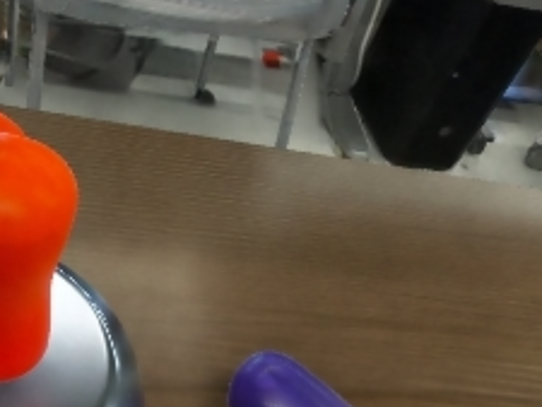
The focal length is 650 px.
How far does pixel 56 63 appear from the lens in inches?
67.07

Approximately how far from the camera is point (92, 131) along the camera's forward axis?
30.8 centimetres

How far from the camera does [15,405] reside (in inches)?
5.32

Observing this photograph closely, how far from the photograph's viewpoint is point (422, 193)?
14.10 inches

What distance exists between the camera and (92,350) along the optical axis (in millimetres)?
154

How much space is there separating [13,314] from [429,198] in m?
0.270

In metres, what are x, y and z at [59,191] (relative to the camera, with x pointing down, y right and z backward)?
(-0.002, -0.039, -0.113)

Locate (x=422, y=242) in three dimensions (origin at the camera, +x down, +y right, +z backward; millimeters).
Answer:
(20, 68, -325)

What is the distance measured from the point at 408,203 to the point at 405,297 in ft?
0.230

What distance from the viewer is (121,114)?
1.617m

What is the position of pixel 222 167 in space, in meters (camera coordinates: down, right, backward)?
(-0.017, -0.026, -0.320)

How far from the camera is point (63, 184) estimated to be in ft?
0.377

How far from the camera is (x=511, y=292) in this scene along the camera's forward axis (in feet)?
1.041

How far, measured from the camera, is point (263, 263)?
27.6cm
